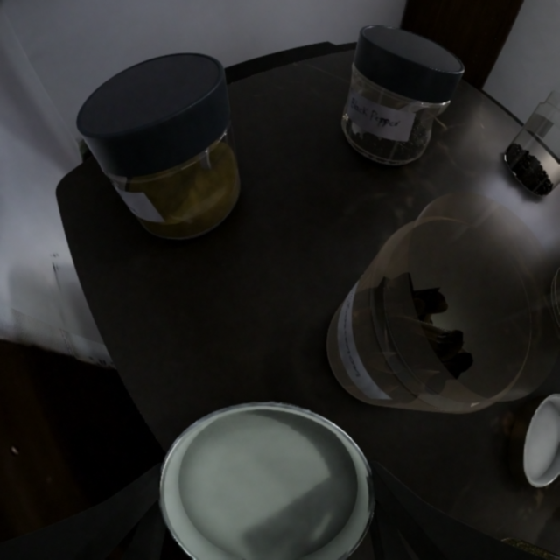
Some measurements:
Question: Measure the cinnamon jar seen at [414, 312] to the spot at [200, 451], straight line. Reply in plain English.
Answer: It's about 9.4 cm.

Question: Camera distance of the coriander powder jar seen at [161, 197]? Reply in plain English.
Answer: Close to 14.7 cm.

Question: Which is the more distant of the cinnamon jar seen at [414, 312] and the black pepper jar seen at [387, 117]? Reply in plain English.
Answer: The black pepper jar, I'd say.

